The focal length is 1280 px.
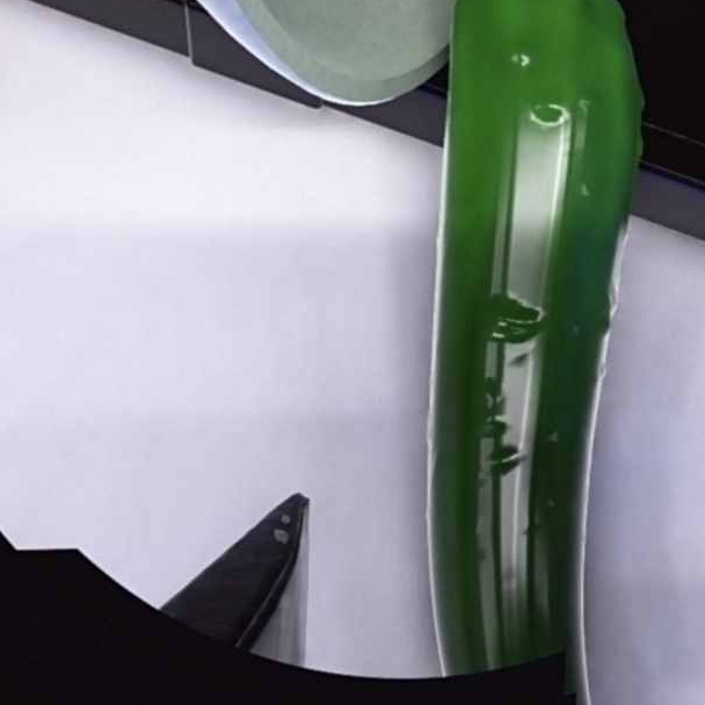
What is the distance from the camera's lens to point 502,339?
192 mm

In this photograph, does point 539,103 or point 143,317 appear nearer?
point 539,103

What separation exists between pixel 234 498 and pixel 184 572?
1.4 centimetres

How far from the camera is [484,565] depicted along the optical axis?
0.634 ft

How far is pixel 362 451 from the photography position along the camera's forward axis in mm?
221

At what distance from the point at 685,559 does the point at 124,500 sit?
9.6 centimetres

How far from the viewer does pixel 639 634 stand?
216mm

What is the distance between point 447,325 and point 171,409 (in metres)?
0.052

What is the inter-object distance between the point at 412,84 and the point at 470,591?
7.9 cm

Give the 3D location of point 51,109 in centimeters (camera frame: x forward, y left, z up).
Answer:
(23.4, 5.5, 4.4)

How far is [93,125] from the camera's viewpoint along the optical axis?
23.4 centimetres

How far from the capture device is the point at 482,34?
19.1cm

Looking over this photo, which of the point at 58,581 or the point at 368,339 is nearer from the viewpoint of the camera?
the point at 58,581

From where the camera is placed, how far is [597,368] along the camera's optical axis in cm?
19.8

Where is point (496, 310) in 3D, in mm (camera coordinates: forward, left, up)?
(192, -22, 6)

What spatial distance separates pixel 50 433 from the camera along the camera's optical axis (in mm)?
217

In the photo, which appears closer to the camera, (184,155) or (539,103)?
(539,103)
